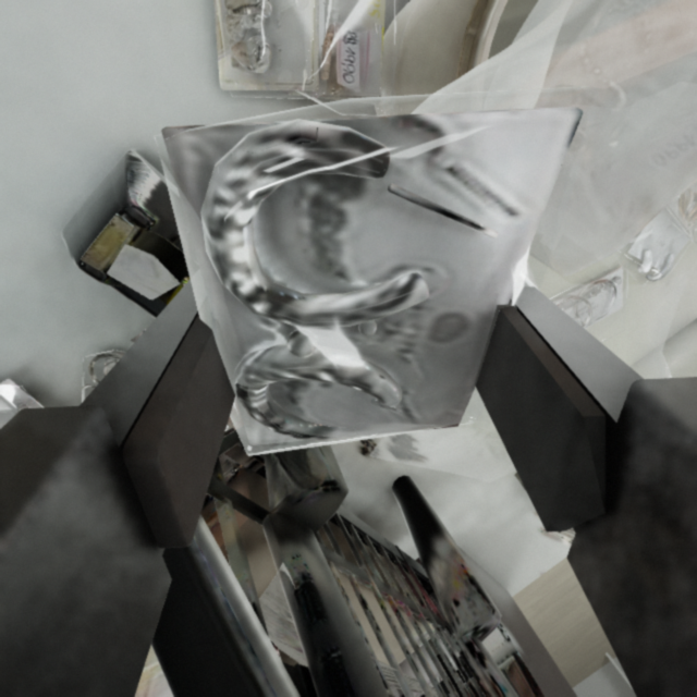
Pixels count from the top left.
**Distance of the black plastic basket at column 215, row 659 from camera < 100 mm? Answer yes or no.**
yes

**Distance of point column 190, row 684 from camera < 50 mm? Answer yes or no.**
no

**Distance of point column 313, row 636 from camera < 57 mm? Answer yes or no.**
no

**Distance of point column 567, row 541 from camera < 400 mm? Answer yes or no.**
no

**Distance of point column 41, row 49 from camera < 100 mm? Answer yes or no.**
no

**Distance of point column 148, row 680 from camera < 100 mm? Answer yes or no.**
no

**depth from camera for point column 90, row 246
(in millimeters)**
172 mm

